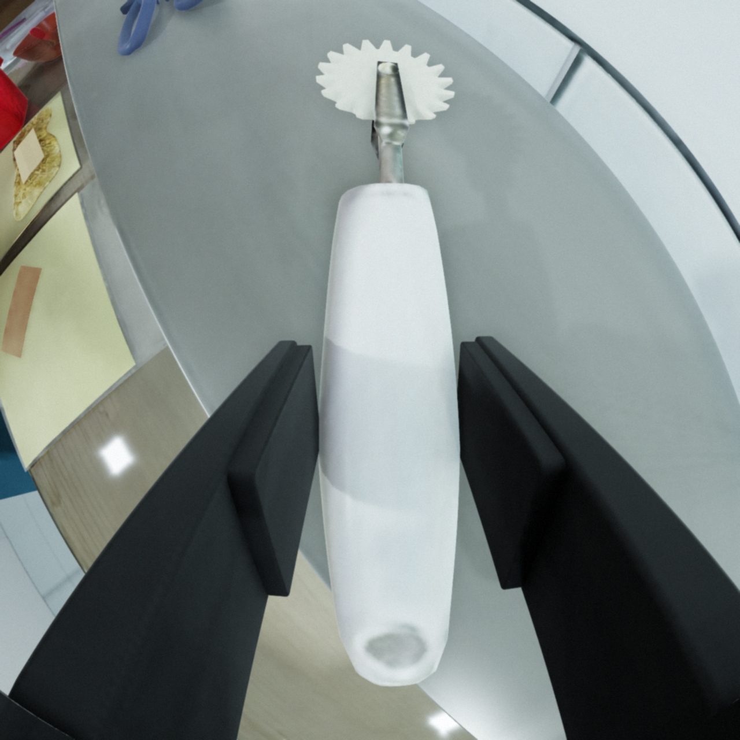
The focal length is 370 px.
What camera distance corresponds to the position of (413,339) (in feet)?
0.233

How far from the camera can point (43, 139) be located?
0.302 meters

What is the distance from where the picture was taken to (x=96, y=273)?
0.291 meters

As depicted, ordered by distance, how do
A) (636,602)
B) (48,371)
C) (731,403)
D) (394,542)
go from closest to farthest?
(636,602) < (394,542) < (731,403) < (48,371)

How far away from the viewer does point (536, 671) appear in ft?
0.345

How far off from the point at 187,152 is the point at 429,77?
9.7 cm

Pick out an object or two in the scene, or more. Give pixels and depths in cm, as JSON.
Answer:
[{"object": "white handled pastry wheel", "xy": [373, 385], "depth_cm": 7.0}, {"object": "blue handled scissors", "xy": [135, 39], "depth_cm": 12.1}, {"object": "orange-brown rectangular slice", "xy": [26, 274], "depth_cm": 29.0}, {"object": "yellow dough sheet", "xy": [77, 355], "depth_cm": 28.5}]

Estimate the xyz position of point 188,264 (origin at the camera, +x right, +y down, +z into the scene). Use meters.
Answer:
(-0.064, -0.037, 0.117)

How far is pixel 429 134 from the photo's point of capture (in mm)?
120

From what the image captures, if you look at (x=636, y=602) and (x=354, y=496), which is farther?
(x=354, y=496)

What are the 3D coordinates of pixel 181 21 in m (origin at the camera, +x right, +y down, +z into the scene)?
(-0.108, -0.201, 0.129)

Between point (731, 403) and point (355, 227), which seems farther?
point (731, 403)

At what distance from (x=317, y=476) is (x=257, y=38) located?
0.198m

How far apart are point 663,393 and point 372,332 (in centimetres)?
12.0

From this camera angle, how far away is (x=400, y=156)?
82 mm

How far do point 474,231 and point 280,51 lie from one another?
0.411ft

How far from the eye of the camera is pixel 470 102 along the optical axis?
0.399 feet

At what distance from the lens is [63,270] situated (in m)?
0.292
